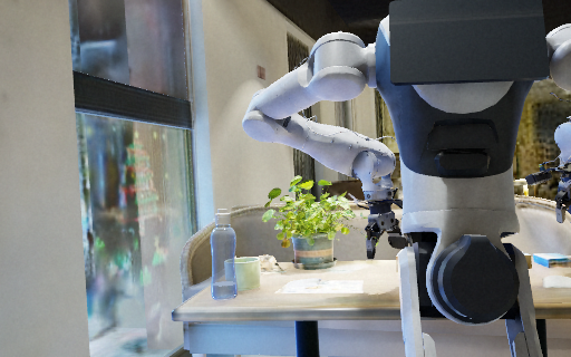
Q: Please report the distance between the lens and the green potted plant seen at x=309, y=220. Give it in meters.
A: 1.85
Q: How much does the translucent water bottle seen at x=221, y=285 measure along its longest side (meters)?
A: 0.19
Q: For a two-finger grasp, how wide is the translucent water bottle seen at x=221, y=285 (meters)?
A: 0.06
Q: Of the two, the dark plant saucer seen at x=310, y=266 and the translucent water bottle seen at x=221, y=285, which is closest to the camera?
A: translucent water bottle
